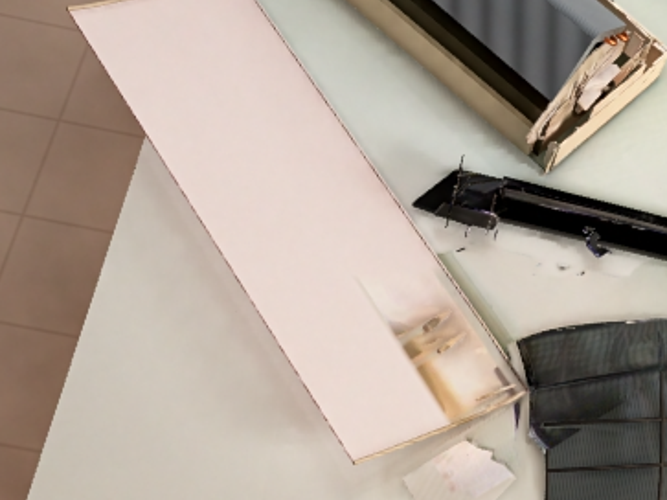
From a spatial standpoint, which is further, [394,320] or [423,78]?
[423,78]

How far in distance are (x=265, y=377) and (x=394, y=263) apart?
0.819ft

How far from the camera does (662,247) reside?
1.527 m

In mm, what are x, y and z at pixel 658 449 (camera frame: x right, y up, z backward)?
(443, -271, -1365)

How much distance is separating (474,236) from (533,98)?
22.0 centimetres

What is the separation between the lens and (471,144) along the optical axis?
161.1cm

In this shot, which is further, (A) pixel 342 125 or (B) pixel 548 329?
(A) pixel 342 125

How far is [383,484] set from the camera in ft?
4.471

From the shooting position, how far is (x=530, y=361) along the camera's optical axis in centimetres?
144.0

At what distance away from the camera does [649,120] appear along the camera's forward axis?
1.637 meters

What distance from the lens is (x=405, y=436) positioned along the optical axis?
1.354 metres

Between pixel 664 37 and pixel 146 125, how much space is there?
0.851m

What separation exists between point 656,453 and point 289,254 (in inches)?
22.81

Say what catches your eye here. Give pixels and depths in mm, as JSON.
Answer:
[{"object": "long black bar", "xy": [561, 208], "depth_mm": 1506}, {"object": "flat whitish scrap", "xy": [451, 477], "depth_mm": 1365}, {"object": "black mesh dust filter", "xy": [614, 418], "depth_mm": 1385}]

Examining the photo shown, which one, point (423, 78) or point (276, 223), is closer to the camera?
point (276, 223)

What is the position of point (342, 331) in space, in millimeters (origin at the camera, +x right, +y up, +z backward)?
(13, -112, -1425)

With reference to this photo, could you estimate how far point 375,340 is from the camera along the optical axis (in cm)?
143.1

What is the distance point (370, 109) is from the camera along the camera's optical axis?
163.7cm
